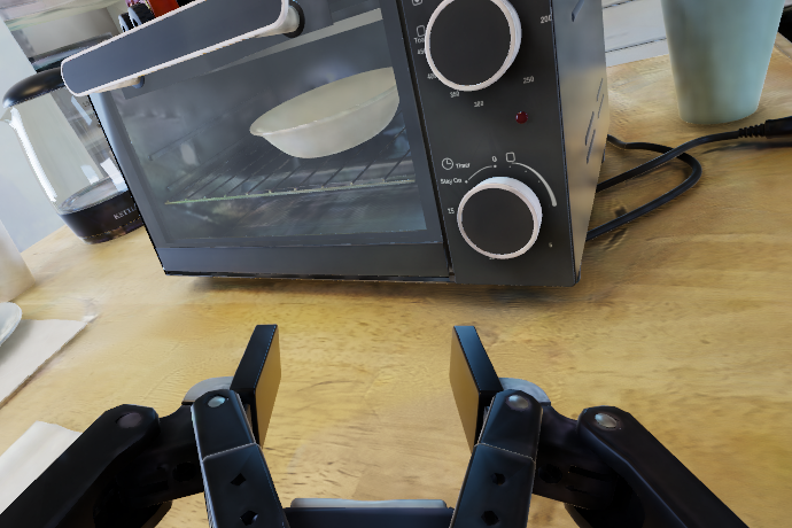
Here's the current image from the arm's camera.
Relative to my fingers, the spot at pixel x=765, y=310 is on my right.
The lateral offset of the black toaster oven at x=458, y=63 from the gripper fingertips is 4.4 centimeters right.
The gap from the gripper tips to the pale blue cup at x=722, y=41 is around 39.1 centimeters.
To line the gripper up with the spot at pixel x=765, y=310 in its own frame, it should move 19.9 centimeters right and 2.3 centimeters down.
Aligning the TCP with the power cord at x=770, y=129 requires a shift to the right.
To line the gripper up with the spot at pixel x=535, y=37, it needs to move 7.7 centimeters right.
